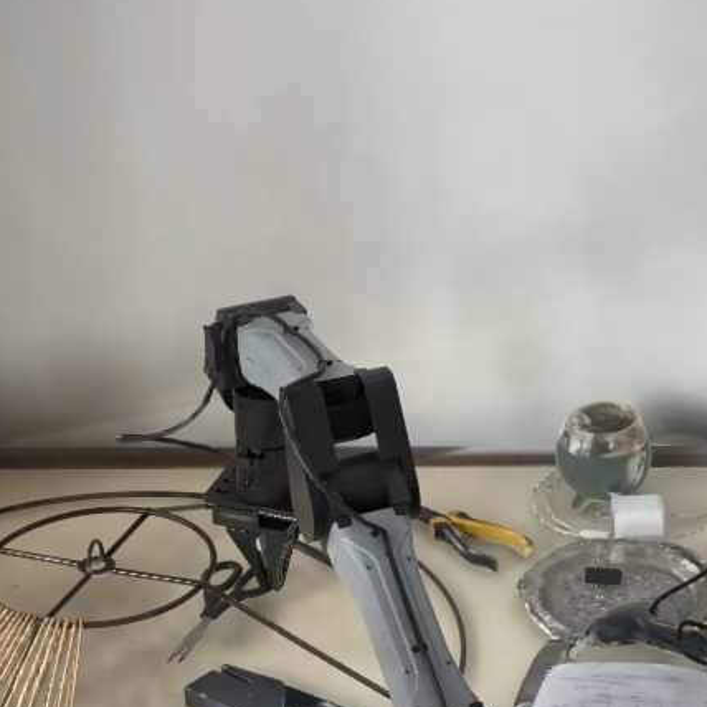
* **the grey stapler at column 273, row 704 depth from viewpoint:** 2.76 m
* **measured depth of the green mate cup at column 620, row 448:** 3.03 m
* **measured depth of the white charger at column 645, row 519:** 3.01 m
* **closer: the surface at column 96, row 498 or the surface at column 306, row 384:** the surface at column 306, row 384
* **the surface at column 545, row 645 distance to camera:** 2.86 m
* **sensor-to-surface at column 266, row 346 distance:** 2.73 m
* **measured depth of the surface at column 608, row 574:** 2.94 m
